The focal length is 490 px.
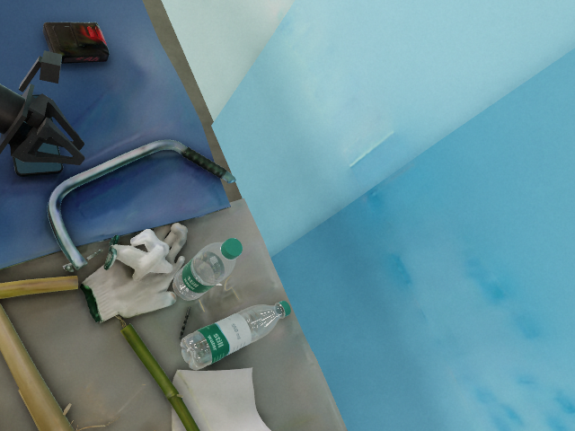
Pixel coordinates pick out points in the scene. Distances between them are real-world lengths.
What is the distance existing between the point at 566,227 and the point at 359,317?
28.93 inches

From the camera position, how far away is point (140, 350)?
80.6 centimetres

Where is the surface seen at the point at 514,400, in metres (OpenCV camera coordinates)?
(0.559, 0.458, 1.226)

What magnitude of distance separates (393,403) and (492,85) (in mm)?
1016

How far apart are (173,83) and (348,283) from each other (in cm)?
87.4

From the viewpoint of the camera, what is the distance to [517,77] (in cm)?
105.6

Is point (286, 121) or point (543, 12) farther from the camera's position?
point (286, 121)

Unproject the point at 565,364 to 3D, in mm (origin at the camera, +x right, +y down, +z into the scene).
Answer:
(614, 329, 1103)

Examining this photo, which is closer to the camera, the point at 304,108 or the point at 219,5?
the point at 304,108

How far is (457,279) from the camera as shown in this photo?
1.275 meters

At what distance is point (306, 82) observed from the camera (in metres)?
1.571

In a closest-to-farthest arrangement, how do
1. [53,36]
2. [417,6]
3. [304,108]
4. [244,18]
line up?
[53,36], [417,6], [304,108], [244,18]

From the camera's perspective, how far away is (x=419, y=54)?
48.39 inches

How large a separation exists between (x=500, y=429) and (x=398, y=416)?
1.191ft

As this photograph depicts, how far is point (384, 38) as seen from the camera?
4.257ft

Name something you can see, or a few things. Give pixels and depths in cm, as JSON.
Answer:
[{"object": "long green bamboo pole", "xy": [183, 413], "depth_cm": 80.1}, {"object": "crumpled white glove", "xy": [129, 257], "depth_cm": 83.6}, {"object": "clear water bottle", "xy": [241, 325], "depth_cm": 86.9}]

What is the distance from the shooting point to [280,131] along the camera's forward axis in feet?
5.693

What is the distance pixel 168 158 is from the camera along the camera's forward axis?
98.5cm
